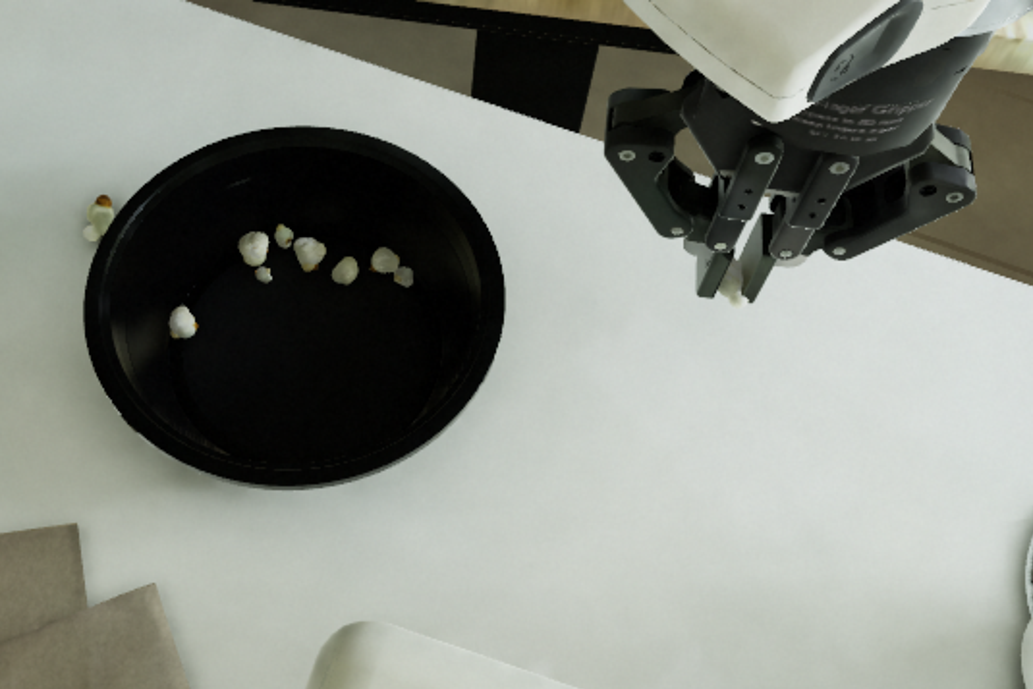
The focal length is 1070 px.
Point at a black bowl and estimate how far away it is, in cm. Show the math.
Position in the image: (275, 400)
Edges: (83, 307), (505, 307)
Apparent size = 505 - 83 = 422 px
Actual size ≈ 18.0 cm
Depth = focal length · actual size / apparent size = 1070 · 18.0 / 422 = 45.6 cm
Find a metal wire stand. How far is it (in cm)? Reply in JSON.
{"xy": [1032, 579], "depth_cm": 47.6}
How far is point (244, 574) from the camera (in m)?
0.462
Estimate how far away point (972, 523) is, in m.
0.494
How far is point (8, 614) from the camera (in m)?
0.445
